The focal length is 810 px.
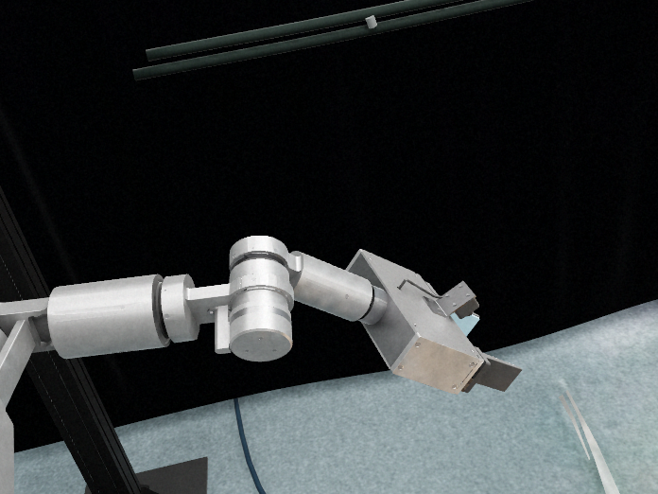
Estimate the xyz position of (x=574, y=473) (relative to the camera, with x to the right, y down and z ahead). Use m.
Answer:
(0.563, 0.519, 1.835)

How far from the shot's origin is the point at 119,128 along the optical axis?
171.0 cm

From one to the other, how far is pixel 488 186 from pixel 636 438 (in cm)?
68.8

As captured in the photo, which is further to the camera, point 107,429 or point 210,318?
point 107,429

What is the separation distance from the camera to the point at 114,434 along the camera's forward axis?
179.3cm

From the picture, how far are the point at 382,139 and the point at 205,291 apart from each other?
1.181 meters

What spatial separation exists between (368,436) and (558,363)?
54.6 centimetres

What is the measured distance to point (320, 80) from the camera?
167.7 cm

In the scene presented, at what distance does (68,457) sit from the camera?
84.53 inches

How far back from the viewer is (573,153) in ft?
6.149

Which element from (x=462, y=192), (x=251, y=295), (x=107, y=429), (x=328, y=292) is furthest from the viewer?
(x=462, y=192)

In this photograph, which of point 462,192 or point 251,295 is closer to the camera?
point 251,295

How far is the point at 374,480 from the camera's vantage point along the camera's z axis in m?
1.913

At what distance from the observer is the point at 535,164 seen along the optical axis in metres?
1.867

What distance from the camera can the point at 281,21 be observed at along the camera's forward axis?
5.302 feet

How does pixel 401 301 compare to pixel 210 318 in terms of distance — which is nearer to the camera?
pixel 210 318

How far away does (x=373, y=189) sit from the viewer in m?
1.868

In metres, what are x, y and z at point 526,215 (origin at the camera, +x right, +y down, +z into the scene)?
(0.470, -0.074, 1.941)

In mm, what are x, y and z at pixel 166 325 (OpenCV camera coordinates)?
(-132, 64, 655)

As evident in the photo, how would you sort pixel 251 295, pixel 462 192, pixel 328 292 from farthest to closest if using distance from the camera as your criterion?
pixel 462 192 > pixel 328 292 > pixel 251 295

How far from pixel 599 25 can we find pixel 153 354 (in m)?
1.286

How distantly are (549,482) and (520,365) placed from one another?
15.50 inches

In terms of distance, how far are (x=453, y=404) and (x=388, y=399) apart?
0.173 meters
